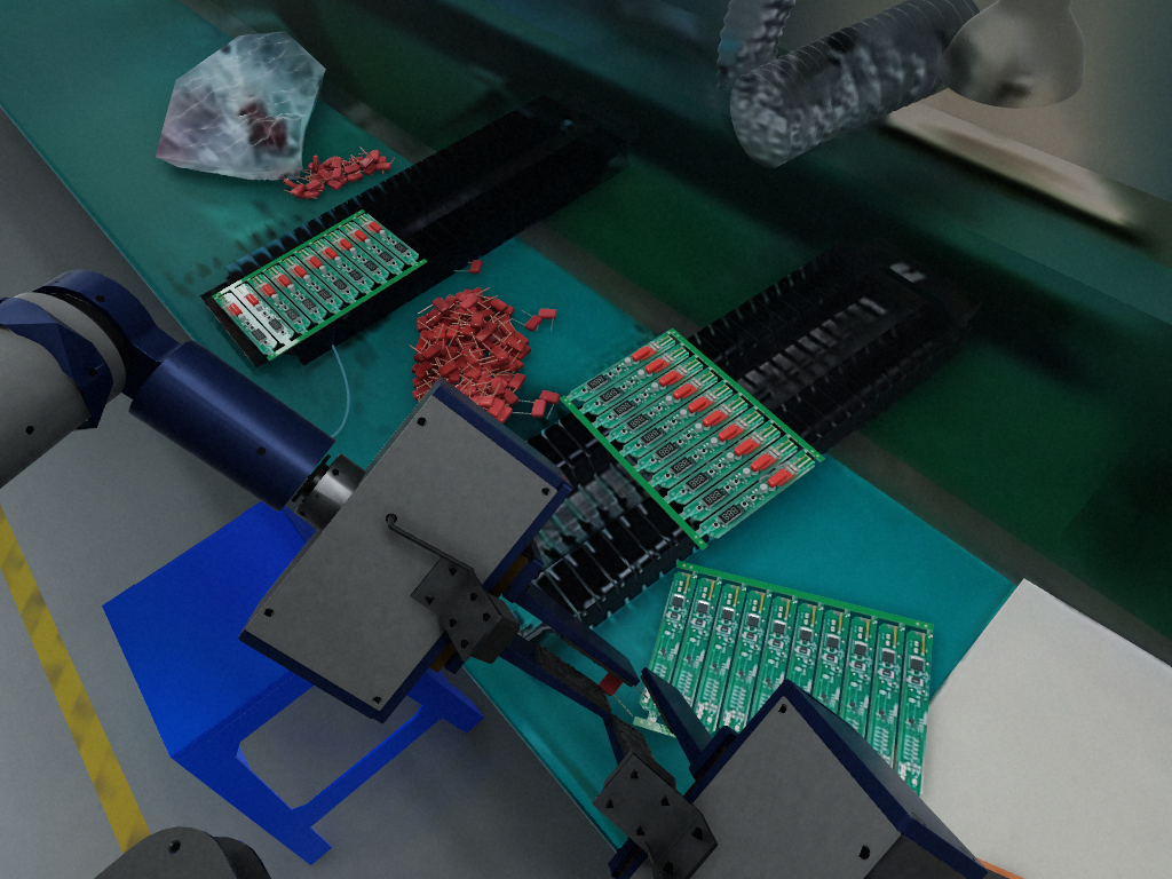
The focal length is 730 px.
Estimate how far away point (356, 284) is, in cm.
67.4
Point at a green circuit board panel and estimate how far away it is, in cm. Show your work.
Pixel: (913, 720)
Edge pixels: (655, 642), (928, 710)
Size in the image = √((928 - 655)² + (710 - 642)²) = 281 px
True size ≈ 16.8 cm
Distance from the camera = focal length × true size / size in the image = 730 × 16.8 / 281 = 43.6 cm
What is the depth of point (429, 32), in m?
1.016
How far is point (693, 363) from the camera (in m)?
0.582
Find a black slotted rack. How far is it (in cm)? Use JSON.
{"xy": [866, 347], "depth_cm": 57.9}
